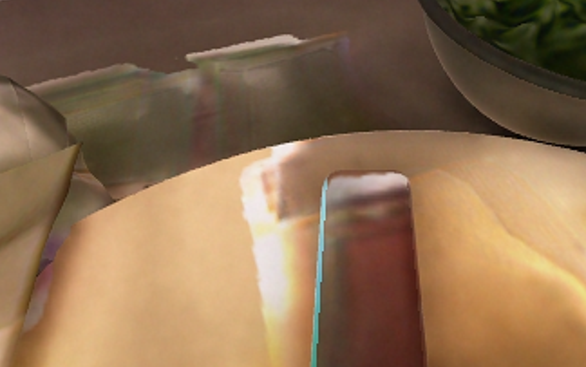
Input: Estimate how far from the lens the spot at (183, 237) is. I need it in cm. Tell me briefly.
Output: Relative to the camera, the spot at (183, 237) sits at a depth of 16.7 cm.
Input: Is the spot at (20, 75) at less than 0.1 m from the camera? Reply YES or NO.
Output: NO
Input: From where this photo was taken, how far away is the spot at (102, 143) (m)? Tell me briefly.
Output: Seen from the camera, the spot at (102, 143) lies at a depth of 0.280 m.
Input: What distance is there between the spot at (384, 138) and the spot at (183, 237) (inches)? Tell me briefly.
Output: The estimated distance from the spot at (183, 237) to the spot at (384, 138) is 4.2 in.
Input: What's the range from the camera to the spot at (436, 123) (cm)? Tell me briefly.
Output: The camera is separated from the spot at (436, 123) by 24.1 cm.
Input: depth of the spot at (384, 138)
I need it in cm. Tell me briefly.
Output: The distance between the lens and the spot at (384, 138) is 18.0 cm.
